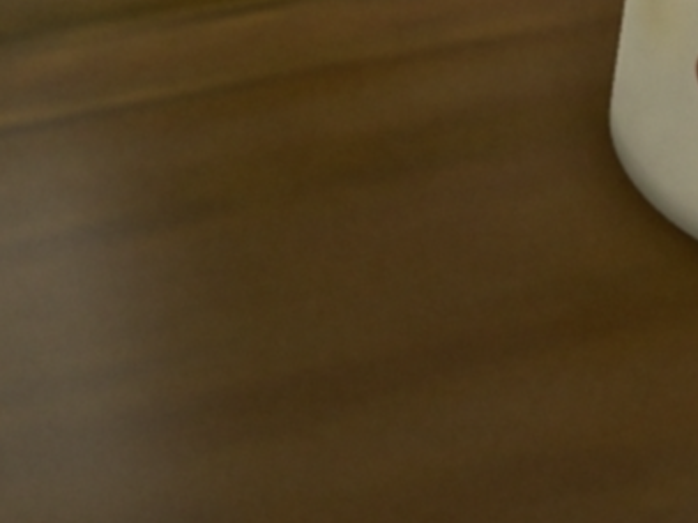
[request] Say how far pixel [97, 167] is from pixel [565, 484]. (Unit: cm) Round it.
[reply] 7 cm
[request] Estimate the true distance between pixel [330, 88] and pixel [620, 457]. (Unit: cm) Round it.
[reply] 7 cm
[request] Which is the far one, pixel [97, 167] or pixel [620, 457]?
[reply] pixel [97, 167]
[request] Would you say pixel [565, 484] or pixel [330, 88] is farther from the camera?
[reply] pixel [330, 88]
[request] In the actual world, pixel [116, 312] is how far from pixel [535, 120], in cm? Round it.
[reply] 6 cm
[request] For this image, is pixel [535, 120] less than 6.6 cm away from the camera?
[reply] no
